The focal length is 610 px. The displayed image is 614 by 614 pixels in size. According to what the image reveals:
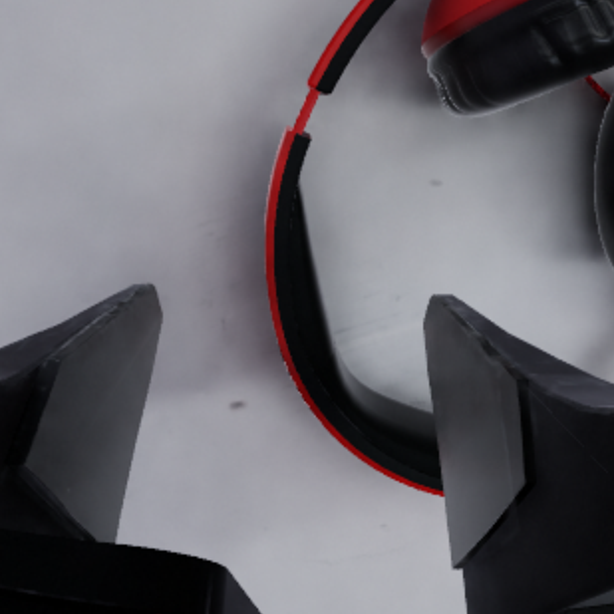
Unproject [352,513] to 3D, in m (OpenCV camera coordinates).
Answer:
(0.018, 0.082, 0.232)

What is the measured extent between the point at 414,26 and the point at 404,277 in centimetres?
9.0

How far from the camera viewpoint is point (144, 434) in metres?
0.218

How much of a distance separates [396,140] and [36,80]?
0.423 feet

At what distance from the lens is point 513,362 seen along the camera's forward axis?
0.094 m

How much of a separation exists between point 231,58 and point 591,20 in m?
0.120

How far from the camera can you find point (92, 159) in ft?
0.650

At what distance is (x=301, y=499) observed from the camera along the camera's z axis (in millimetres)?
229

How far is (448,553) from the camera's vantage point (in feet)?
0.788

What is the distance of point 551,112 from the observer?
8.23 inches

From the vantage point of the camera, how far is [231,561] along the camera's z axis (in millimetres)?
232

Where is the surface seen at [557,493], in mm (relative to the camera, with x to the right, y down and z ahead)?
(33, 24, 73)

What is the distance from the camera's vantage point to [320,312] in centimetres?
17.8

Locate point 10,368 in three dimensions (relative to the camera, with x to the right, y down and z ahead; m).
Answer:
(-0.045, 0.009, 0.085)

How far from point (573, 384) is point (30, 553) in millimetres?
76

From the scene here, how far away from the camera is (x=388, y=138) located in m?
0.206
